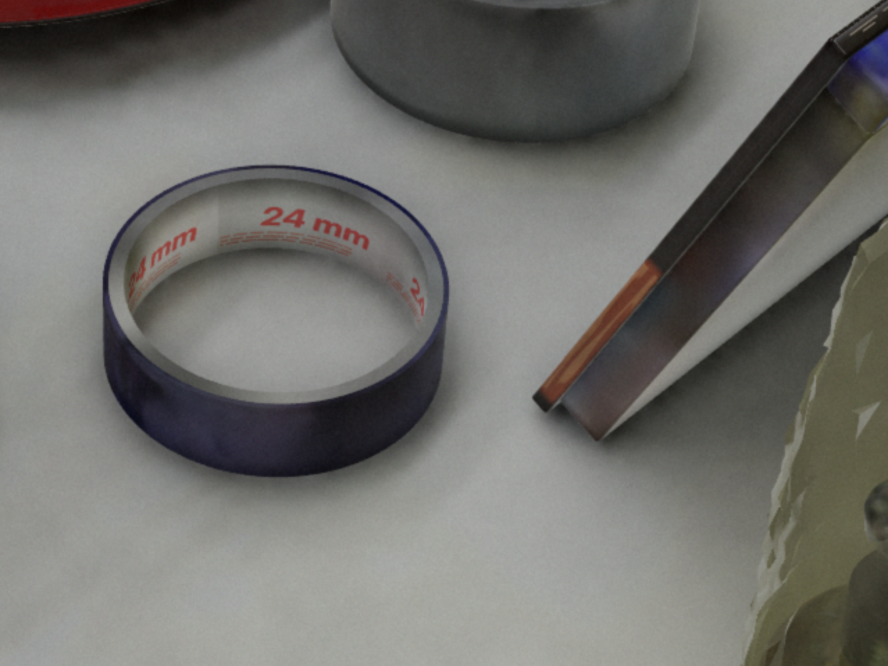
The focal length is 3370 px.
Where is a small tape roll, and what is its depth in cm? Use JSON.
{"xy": [132, 270], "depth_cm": 85.6}
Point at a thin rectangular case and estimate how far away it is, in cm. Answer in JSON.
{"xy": [787, 202], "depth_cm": 74.5}
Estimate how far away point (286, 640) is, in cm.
79.7
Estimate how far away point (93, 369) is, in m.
0.854
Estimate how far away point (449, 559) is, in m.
0.817
